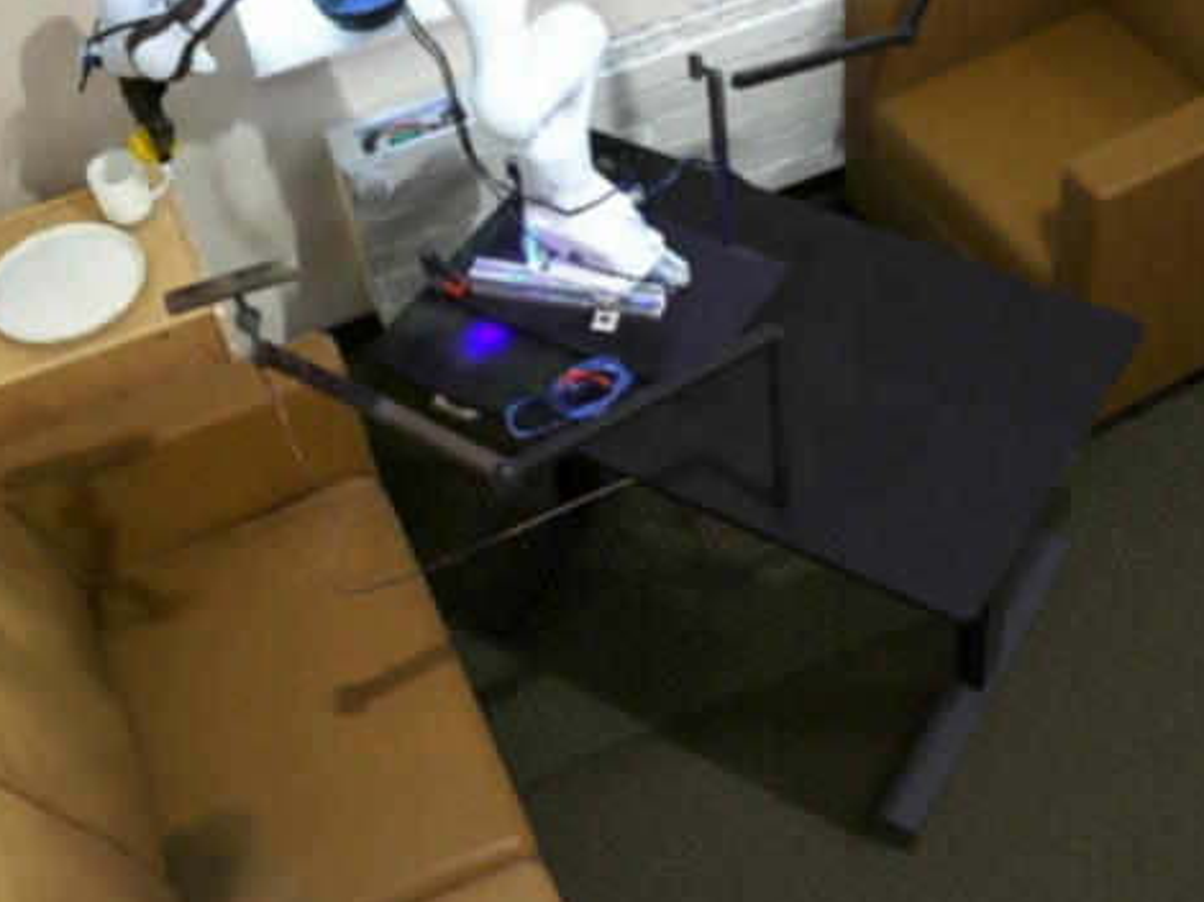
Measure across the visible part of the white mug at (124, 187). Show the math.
Real span: about 11.4 cm
Edge pixels: (87, 173), (153, 198)
Span in pixels = sqrt((153 - 87)^2 + (198 - 173)^2) = 71 px
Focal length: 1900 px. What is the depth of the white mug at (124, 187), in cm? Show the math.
Distance from the camera = focal length * real span / span in pixels = 1900 * 11.4 / 71 = 305.1 cm
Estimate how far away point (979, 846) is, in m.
3.070
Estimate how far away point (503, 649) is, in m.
3.398
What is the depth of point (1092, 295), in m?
3.226
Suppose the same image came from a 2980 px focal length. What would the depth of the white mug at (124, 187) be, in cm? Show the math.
Distance from the camera = focal length * real span / span in pixels = 2980 * 11.4 / 71 = 478.5 cm
